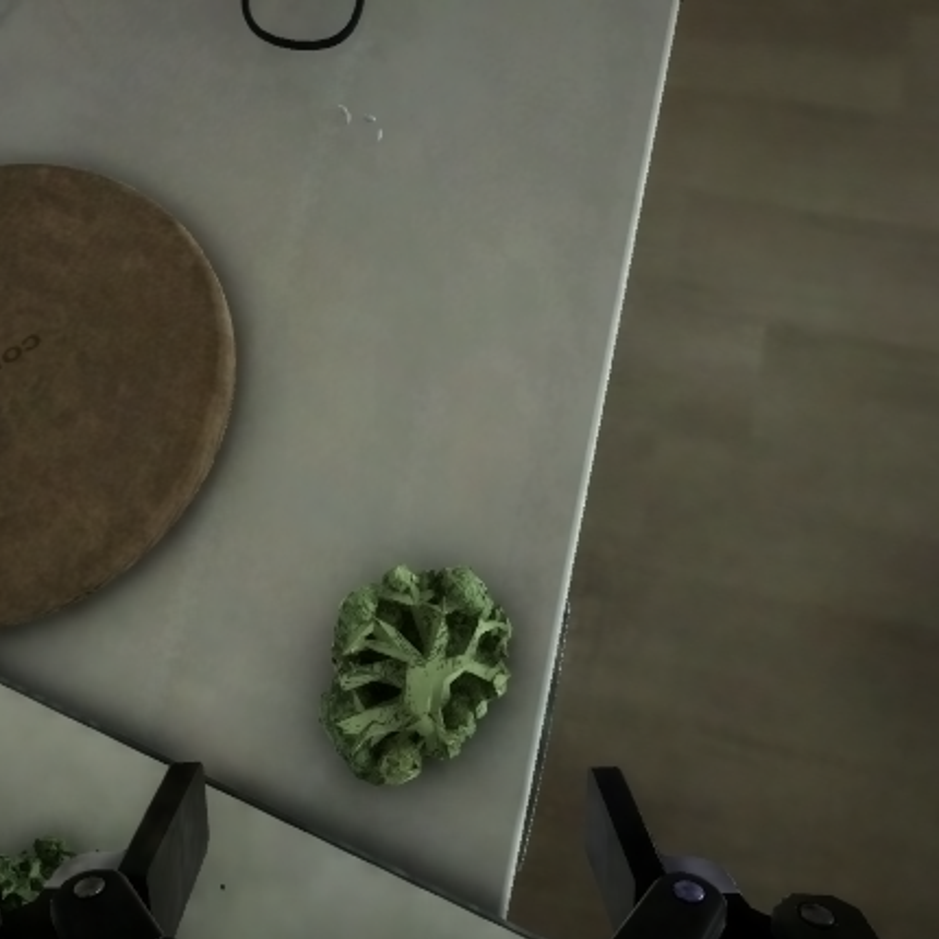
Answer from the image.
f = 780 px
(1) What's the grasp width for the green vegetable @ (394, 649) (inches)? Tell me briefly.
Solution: The real-world width of the green vegetable @ (394, 649) is close to 2.5in.
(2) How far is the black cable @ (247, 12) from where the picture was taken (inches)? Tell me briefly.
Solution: The estimated depth of the black cable @ (247, 12) from the camera is 12.8in.
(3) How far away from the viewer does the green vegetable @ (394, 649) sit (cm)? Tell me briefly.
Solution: The estimated depth of the green vegetable @ (394, 649) from the camera is 22.3cm.
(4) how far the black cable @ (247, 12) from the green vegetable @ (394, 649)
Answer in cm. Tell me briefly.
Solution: The real-world distance between the black cable @ (247, 12) and the green vegetable @ (394, 649) is approximately 28.0cm.
